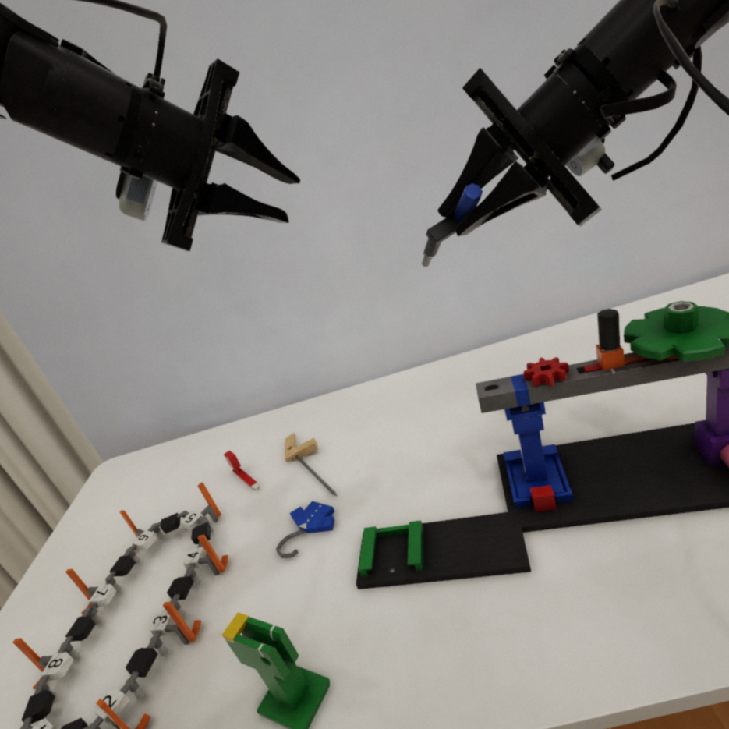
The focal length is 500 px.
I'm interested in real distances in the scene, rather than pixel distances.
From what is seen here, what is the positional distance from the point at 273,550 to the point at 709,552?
1.384 ft

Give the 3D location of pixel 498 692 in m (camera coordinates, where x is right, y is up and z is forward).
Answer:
(0.100, -0.244, 0.368)

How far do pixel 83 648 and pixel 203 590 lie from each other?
0.134 m

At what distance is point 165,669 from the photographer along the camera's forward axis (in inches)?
18.40

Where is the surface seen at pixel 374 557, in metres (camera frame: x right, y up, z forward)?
(0.010, -0.196, 0.502)

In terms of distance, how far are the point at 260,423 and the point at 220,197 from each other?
50.7 centimetres

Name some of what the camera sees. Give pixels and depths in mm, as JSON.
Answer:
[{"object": "beam", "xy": [592, 374], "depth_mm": 455}, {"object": "green post", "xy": [301, 685], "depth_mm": 398}, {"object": "chain", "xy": [51, 668], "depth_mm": 474}, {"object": "green gear", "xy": [687, 329], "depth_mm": 426}, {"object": "crank", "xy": [464, 203], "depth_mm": 410}, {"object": "blue post", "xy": [532, 462], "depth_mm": 510}]

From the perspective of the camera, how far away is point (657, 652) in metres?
0.361

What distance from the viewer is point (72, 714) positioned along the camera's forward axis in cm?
45.3

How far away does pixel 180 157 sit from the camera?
369mm

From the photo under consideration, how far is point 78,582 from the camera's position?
55.3cm

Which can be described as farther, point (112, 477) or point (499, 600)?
point (112, 477)

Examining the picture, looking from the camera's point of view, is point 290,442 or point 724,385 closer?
point 724,385

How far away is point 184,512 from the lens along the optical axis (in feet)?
2.077

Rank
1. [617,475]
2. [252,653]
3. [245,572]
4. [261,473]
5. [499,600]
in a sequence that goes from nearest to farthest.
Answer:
[252,653], [499,600], [617,475], [245,572], [261,473]

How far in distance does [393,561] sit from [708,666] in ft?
0.840

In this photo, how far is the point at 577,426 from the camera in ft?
1.972

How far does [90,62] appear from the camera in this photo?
1.104 ft
